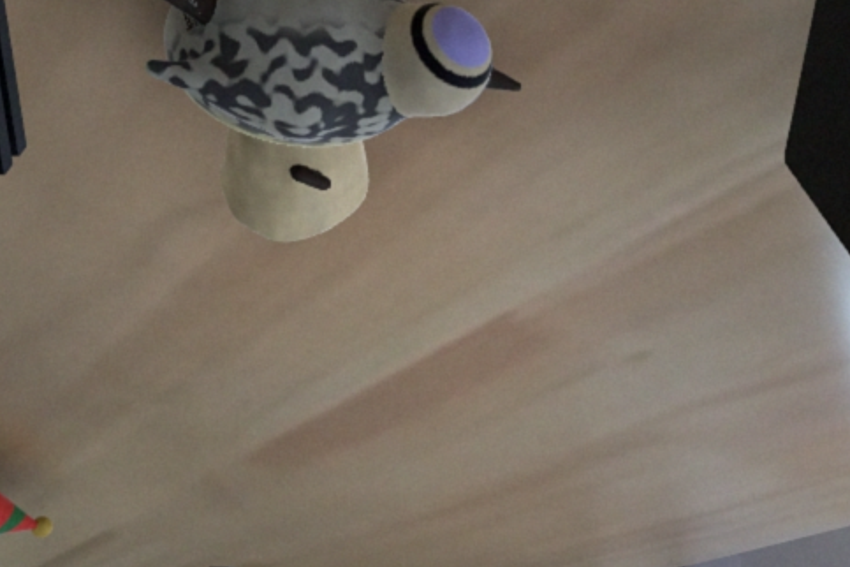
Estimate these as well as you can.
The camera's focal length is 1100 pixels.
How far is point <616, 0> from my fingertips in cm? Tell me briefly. 7 cm away.
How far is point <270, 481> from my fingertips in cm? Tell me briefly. 30 cm away.
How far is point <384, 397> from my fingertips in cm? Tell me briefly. 22 cm away.
